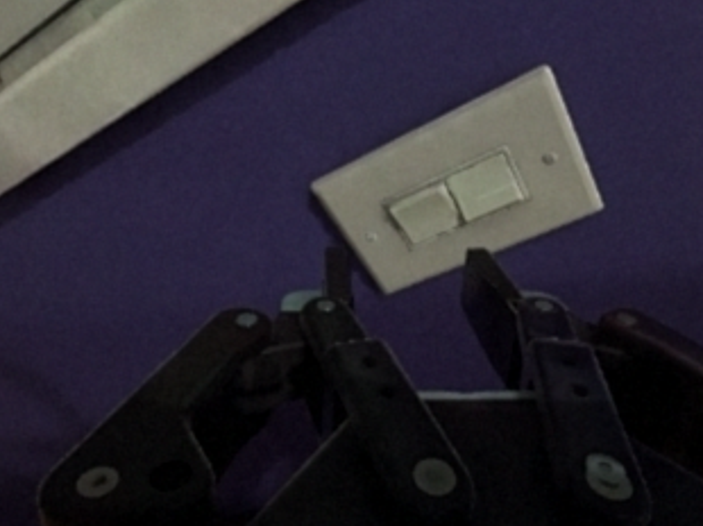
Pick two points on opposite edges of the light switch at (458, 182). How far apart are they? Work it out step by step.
True size ~ 12.3 cm
Edge pixels: (340, 230), (575, 136)
Size in pixels = sqrt((575 - 340)**2 + (230 - 136)**2) = 253 px
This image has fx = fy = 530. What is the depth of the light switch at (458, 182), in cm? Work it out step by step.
Distance from the camera = focal length * true size / size in pixels = 530 * 12.3 / 253 = 25.8 cm
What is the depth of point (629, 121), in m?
0.25
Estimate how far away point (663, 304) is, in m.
0.30
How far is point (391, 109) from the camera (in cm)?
25.2
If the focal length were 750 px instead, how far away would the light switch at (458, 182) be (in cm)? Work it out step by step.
Distance from the camera = focal length * true size / size in pixels = 750 * 12.3 / 253 = 36.5 cm
